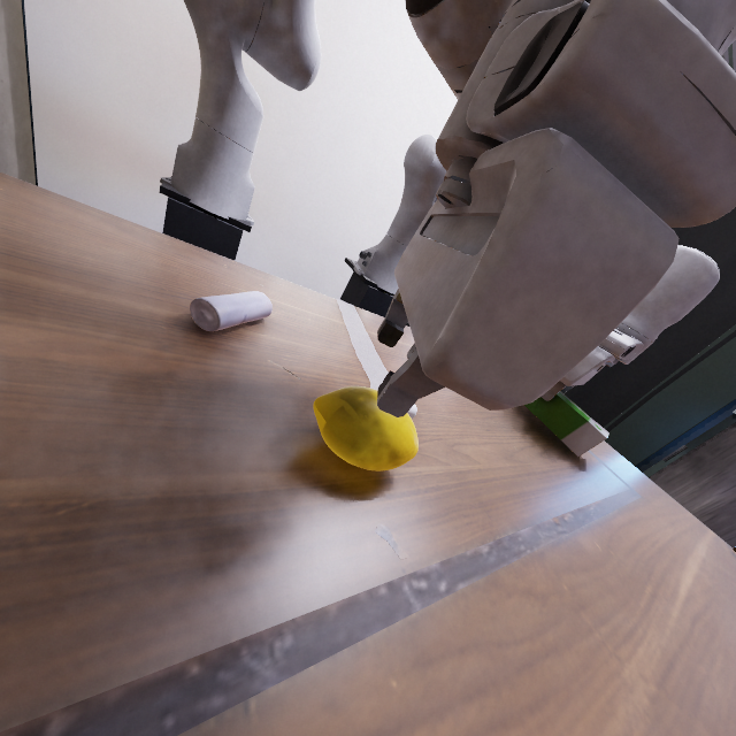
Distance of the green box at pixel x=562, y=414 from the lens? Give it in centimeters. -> about 48.7 cm
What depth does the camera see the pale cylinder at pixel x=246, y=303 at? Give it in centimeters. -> about 28.3 cm
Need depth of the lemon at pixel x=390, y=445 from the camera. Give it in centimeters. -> about 18.7 cm
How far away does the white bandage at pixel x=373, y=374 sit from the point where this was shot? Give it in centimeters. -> about 35.8 cm
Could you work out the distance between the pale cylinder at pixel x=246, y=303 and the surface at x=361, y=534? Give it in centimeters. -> about 24.2 cm
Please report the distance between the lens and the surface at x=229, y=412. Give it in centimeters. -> about 19.7 cm
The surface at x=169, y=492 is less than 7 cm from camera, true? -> nope
